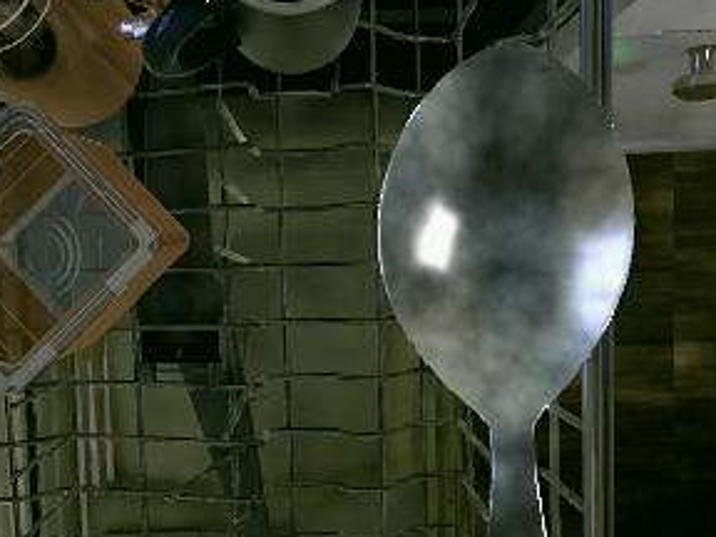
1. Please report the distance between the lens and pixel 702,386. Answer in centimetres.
About 110.4 centimeters
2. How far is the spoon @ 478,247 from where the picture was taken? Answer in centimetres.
About 14.5 centimeters
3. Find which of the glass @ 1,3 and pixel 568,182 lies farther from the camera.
The glass @ 1,3
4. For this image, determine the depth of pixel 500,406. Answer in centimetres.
About 13.6 centimeters
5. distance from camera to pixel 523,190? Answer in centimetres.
About 14.1 centimeters
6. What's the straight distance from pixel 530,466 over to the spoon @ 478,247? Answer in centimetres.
About 3.8 centimeters
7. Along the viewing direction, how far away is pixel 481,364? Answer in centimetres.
About 14.0 centimeters
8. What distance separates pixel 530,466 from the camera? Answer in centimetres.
About 13.3 centimeters
